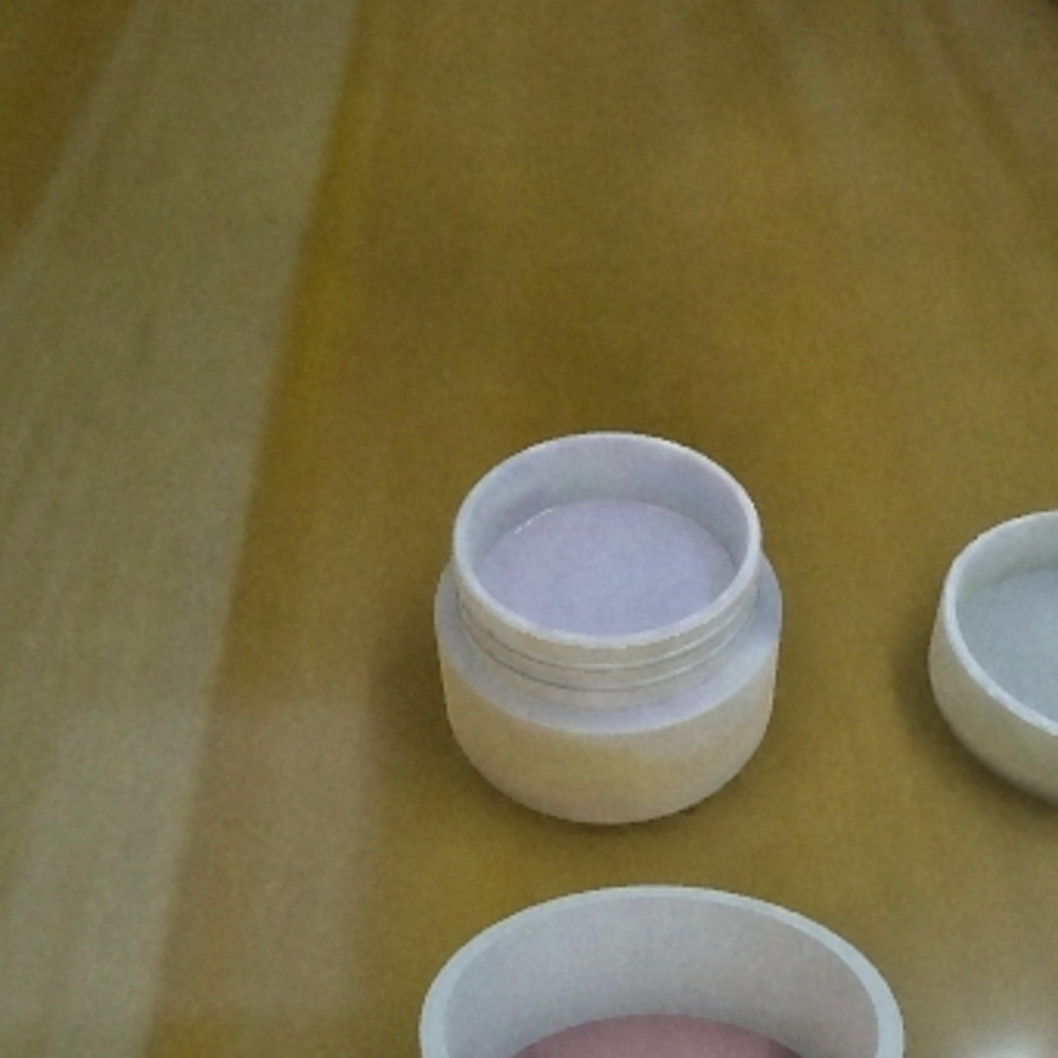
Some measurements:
**Question:** Would you mind estimating how wide the open white gel pot at pixel 556,560 is?
**Answer:** 3.3 cm

**Question:** Checking: how far is the open white gel pot at pixel 556,560 from my camera right now?
**Answer:** 13.8 cm

